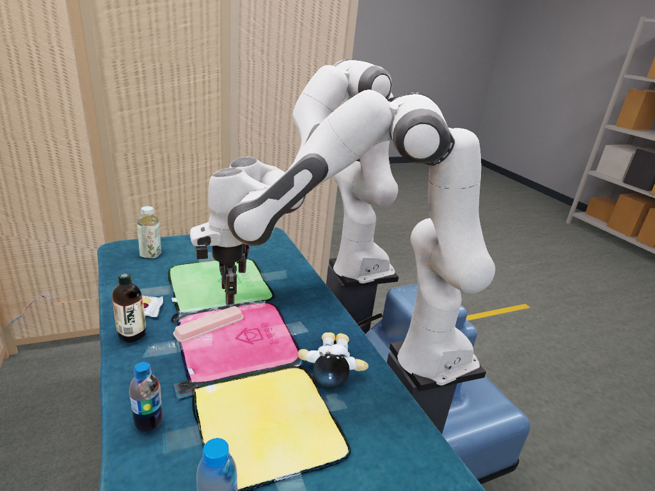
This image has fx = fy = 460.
nearer of the small cola bottle @ 150,386 and the pink mat @ 268,333: small cola bottle
depth reading for the spot at 397,114 (centimeters): 91
measured depth of the dark brown bottle @ 128,329 (centimeters): 119
depth of the long pink box @ 217,318 (centimeters): 130
measured depth of the yellow mat @ 235,410 (centimeters): 105
